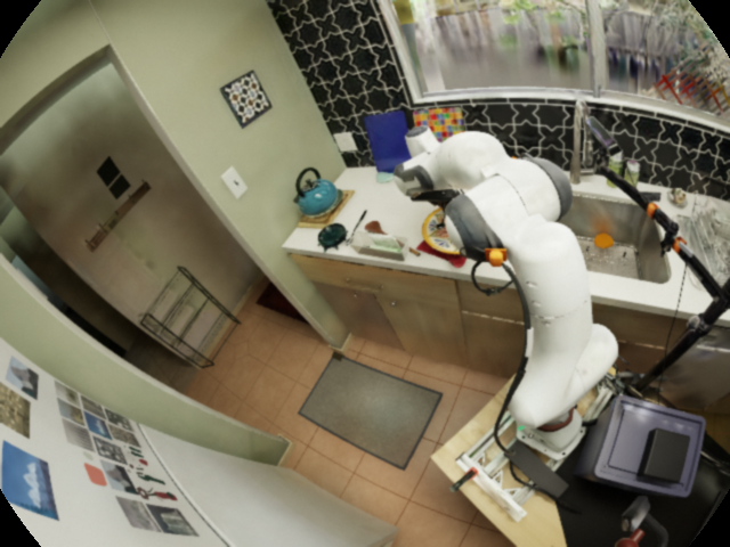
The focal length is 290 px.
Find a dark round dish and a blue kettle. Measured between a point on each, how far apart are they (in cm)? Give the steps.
Dark round dish: pixel (333, 234), depth ≈ 122.6 cm
Blue kettle: pixel (321, 204), depth ≈ 128.1 cm
Gap across the image ≈ 15.8 cm
Depth gap = 128.1 − 122.6 = 5.5 cm
Total distance = √(gap across the image² + depth gap²) = √(15.8² + 5.5²) = 16.7 cm
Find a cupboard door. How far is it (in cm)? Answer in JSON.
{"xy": [366, 324], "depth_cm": 165.8}
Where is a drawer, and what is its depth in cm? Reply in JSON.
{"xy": [335, 269], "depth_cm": 127.6}
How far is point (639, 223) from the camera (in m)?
0.830
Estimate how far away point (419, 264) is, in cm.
97.8
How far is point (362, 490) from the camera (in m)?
1.290
